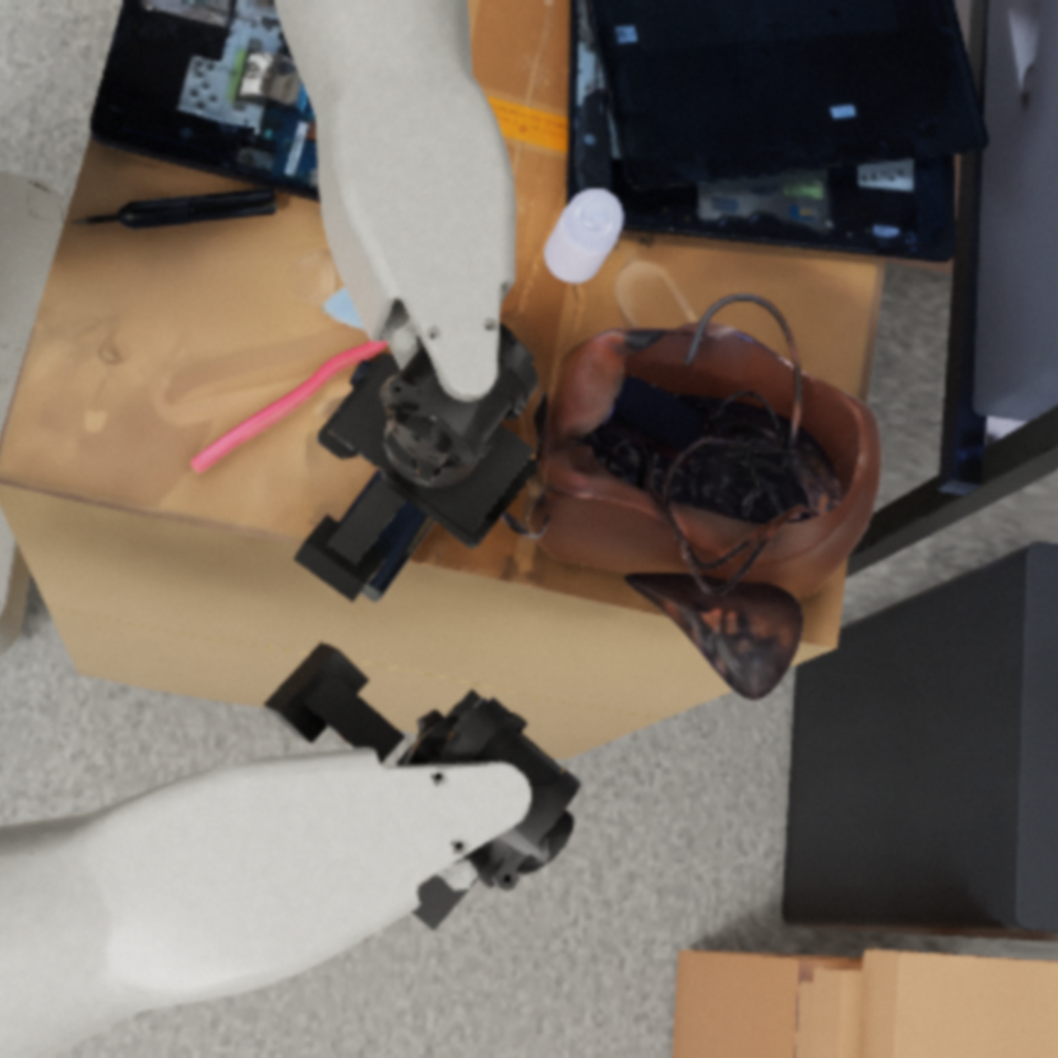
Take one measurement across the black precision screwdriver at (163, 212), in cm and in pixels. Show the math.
Actual size ≈ 13.0 cm
Edges: (71, 222), (276, 200)
Size in pixels = √((276 − 71)² + (222 − 200)²) = 206 px
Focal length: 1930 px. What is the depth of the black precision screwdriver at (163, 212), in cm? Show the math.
Depth = focal length × actual size / size in pixels = 1930 × 13.0 / 206 = 121.8 cm
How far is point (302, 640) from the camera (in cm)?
169.6
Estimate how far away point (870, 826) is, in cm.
210.9
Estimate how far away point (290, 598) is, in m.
1.486
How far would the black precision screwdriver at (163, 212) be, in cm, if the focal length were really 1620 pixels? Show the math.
Depth = focal length × actual size / size in pixels = 1620 × 13.0 / 206 = 102.2 cm
